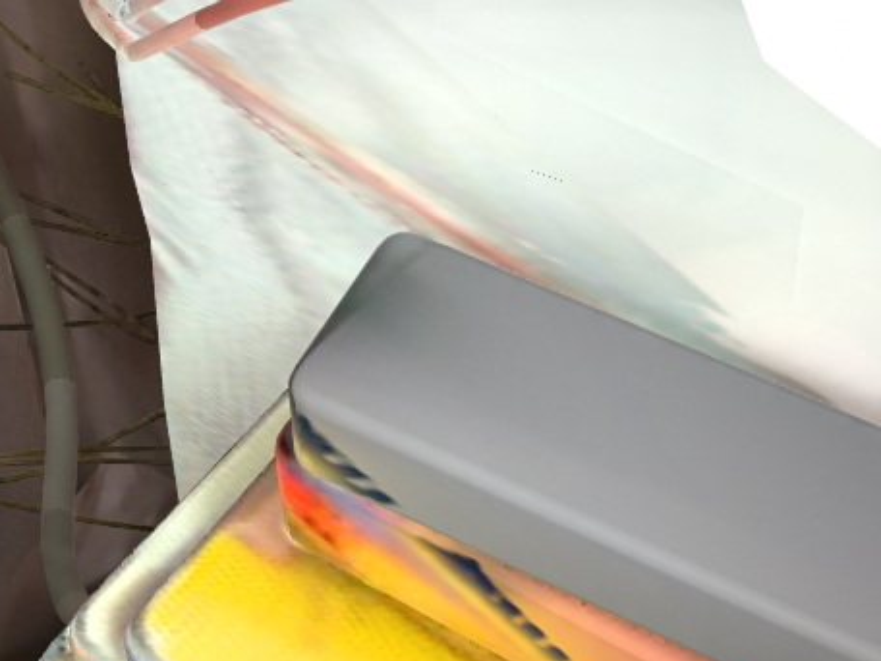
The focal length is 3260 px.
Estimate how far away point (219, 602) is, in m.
0.41
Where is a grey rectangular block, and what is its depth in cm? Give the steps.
Location: (565, 468)
Edges: (568, 593), (684, 344)
Apparent size = √((684 - 568)² + (593 - 344)²) = 275 px
Real size ≈ 3.4 cm
Depth = focal length · real size / apparent size = 3260 · 3.4 / 275 = 40.3 cm
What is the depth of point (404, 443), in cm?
37.7
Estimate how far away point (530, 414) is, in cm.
37.8
